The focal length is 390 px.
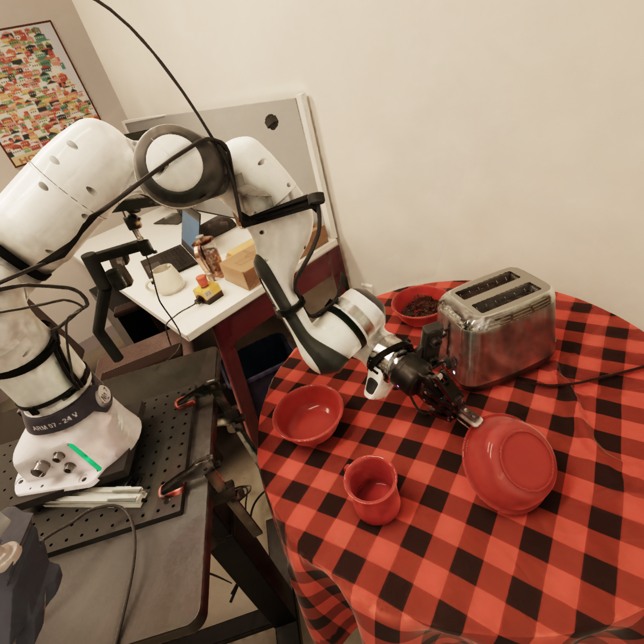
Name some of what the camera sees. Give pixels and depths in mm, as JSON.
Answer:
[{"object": "red mug", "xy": [378, 486], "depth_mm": 732}, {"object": "silver toaster", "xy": [489, 352], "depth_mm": 792}, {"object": "red bowl", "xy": [527, 458], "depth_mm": 614}]

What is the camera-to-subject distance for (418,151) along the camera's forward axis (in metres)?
1.222

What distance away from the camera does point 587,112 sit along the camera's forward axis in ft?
2.844

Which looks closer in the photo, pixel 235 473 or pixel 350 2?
pixel 350 2

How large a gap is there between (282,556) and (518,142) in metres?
1.441

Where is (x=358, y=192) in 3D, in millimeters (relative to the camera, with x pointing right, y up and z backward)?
(140, 496, -1508)

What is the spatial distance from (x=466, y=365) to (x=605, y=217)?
0.535 metres

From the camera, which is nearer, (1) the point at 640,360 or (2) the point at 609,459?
(2) the point at 609,459

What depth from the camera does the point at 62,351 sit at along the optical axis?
23.35 inches

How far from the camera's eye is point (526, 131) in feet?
3.197

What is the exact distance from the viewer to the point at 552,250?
1090mm

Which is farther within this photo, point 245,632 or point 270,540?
point 270,540

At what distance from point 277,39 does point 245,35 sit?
189 millimetres

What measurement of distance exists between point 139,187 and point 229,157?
14.1 cm

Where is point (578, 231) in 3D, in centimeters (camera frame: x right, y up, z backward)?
(66.4, 23.3, -101.4)

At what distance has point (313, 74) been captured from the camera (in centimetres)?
135.4

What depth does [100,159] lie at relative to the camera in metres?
0.515

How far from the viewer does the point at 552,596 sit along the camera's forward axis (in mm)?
544
